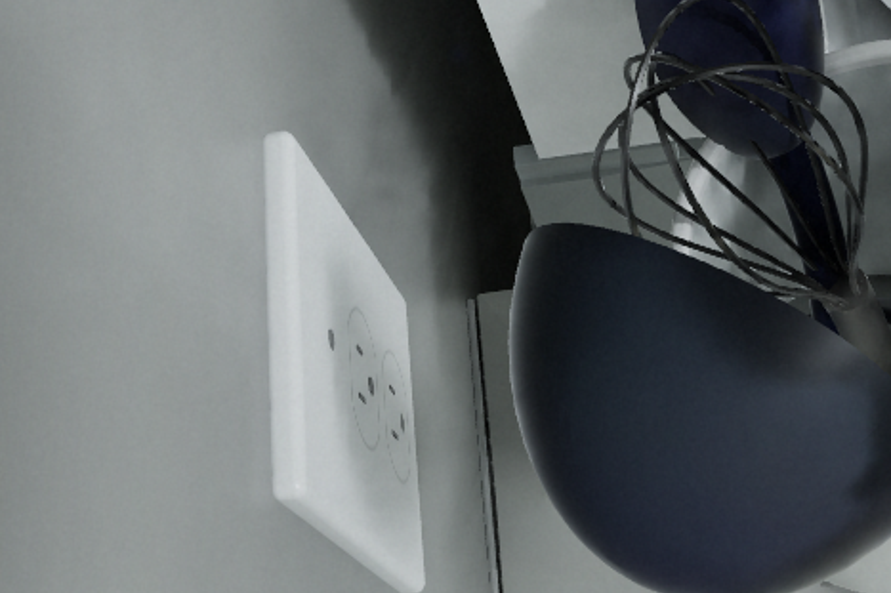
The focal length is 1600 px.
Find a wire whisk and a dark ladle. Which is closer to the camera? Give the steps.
Wire whisk: pixel (857, 328), depth ≈ 46.7 cm
Dark ladle: pixel (722, 399), depth ≈ 26.7 cm
Depths: 26.7 < 46.7
Closer to the camera: dark ladle
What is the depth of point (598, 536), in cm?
28.9
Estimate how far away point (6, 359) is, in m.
0.224
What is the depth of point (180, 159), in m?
0.312
